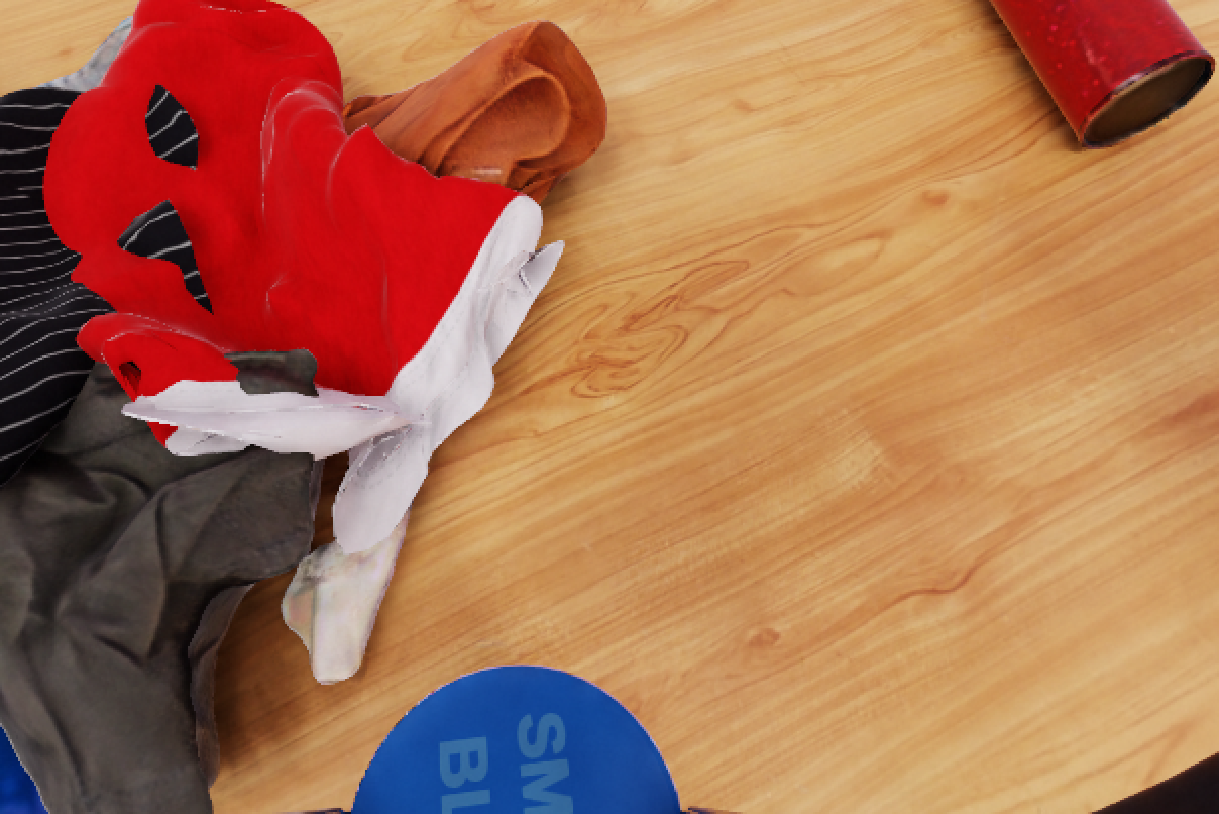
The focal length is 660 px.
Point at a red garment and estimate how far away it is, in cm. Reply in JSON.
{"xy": [255, 75], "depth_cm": 22.9}
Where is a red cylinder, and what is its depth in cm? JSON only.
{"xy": [1090, 53], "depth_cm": 23.8}
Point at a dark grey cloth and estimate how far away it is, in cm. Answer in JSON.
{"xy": [148, 550], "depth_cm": 15.2}
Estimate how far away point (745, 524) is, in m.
0.21
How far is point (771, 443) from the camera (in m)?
0.22
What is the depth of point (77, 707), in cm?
14.6
